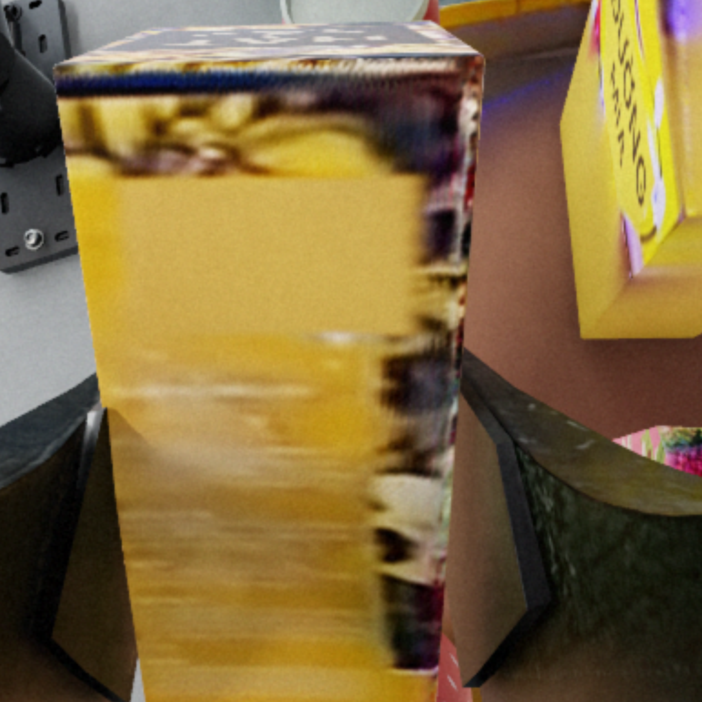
point 619,286 camera range: 25cm
the orange flower box at pixel 246,246 camera range: 9cm
point 79,526 camera range: 9cm
point 530,597 camera range: 9cm
